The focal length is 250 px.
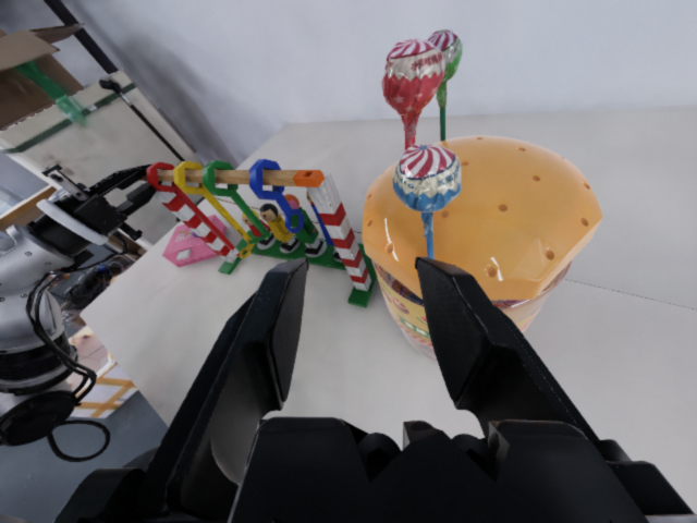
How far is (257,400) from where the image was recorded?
61mm

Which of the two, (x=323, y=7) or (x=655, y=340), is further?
(x=323, y=7)

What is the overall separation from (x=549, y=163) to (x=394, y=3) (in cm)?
60.0

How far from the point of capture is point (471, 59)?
0.522 m

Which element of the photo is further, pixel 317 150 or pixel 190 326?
pixel 317 150

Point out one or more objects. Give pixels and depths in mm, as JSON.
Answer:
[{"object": "bar", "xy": [300, 177], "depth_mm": 206}, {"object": "green hanger", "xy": [246, 209], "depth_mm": 297}, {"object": "blue lollipop", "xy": [416, 186], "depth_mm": 90}, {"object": "red lollipop", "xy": [412, 61], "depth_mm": 98}, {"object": "yellow hanger", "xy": [179, 179], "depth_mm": 276}]

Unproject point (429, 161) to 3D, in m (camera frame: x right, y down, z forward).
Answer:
(0.029, -0.035, 0.086)

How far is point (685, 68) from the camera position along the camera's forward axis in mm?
402

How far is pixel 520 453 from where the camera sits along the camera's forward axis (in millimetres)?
23

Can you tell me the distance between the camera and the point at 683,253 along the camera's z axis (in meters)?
0.294

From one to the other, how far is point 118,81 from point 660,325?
1.414m

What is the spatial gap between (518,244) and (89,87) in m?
1.229

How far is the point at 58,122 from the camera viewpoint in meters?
0.734

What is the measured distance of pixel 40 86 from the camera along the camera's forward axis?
0.701 m

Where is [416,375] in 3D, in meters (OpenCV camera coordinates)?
(0.082, 0.137, 0.296)

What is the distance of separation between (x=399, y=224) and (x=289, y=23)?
0.787 meters

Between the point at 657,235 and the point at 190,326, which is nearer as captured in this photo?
the point at 657,235

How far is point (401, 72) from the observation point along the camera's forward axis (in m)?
0.100
